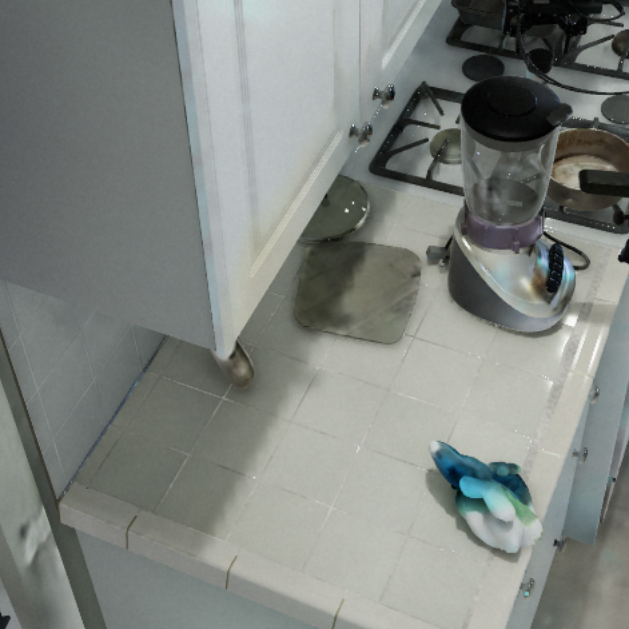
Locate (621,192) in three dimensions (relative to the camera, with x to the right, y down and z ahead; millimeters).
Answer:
(409, -163, 1632)

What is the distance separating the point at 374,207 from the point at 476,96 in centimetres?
44.0

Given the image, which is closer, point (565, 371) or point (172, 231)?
point (172, 231)

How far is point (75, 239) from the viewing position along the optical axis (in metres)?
1.24

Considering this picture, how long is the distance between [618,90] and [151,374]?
1.06 m

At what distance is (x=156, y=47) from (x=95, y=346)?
746 mm

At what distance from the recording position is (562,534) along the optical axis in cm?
264.7

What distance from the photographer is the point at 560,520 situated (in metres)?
2.40

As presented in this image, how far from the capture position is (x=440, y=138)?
2210 mm

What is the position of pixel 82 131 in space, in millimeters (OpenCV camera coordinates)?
(-217, -171, 1111)

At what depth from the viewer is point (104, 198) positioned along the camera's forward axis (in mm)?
1171

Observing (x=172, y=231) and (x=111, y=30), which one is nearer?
(x=111, y=30)

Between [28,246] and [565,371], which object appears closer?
[28,246]

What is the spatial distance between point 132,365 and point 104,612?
1.455 ft

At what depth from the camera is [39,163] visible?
1174 millimetres

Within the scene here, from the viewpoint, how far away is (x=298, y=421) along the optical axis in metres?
1.78

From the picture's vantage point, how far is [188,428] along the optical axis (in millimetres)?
1775

